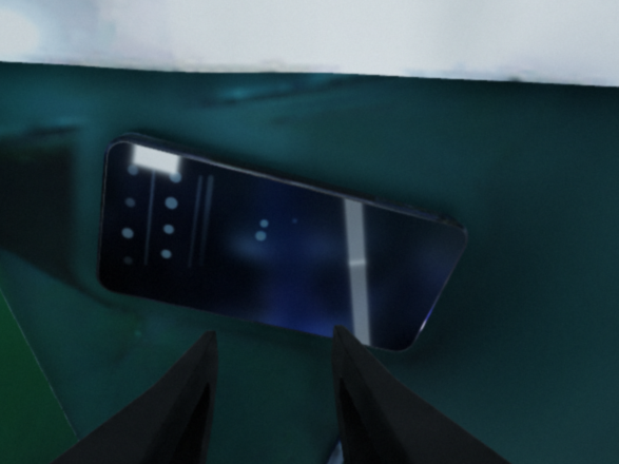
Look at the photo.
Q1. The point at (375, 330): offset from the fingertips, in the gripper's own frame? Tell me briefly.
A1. It's 0.051 metres right, 0.047 metres down and 0.057 metres forward.

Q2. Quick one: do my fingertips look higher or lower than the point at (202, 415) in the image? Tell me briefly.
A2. In the image, the fingertips appear higher than the point at (202, 415).

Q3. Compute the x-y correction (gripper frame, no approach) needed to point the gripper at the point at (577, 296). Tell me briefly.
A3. Go 0.160 metres right and 0.036 metres down.

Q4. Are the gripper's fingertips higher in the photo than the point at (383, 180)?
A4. No.

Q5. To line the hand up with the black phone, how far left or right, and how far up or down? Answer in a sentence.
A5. Depth aside, aligning with the black phone needs a move of 0.003 metres left and 0.007 metres up.

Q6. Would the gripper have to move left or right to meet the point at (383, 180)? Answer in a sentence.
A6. In the photo, the point at (383, 180) is found to the right of the gripper.

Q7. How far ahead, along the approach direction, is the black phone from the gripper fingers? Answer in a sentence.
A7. Only counting the approach direction, the black phone is forward of the fingertip plane by 0.060 metres.

